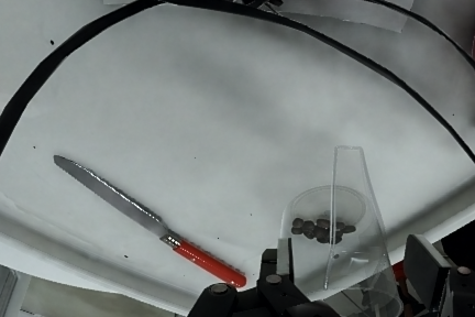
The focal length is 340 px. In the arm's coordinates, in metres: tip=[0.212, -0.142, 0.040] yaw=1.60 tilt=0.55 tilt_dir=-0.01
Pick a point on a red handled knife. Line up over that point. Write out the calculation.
Red handled knife: pixel (140, 219)
Where the gripper would land: (335, 156)
Gap right in the picture ~ -0.146 m
Gap up in the picture ~ -0.059 m
Picture right, in the arm's axes = (cos(yaw), sin(yaw)) = (cos(1.60), sin(1.60)) = (-0.029, 1.000)
Picture up, in the arm's axes = (-sin(yaw), cos(yaw)) = (-1.000, -0.029)
Move = gap right * picture right + gap up * picture up = -0.146 * (-0.029, 1.000) + (-0.059) * (-1.000, -0.029) = (0.063, -0.144) m
Target = tip + move = (0.212, -0.142) + (0.063, -0.144) = (0.275, -0.286) m
Distance to move = sqrt(0.063**2 + (-0.144)**2) = 0.157 m
Lined up before moving (within 0.02 m)? 0.157 >= 0.02, so no
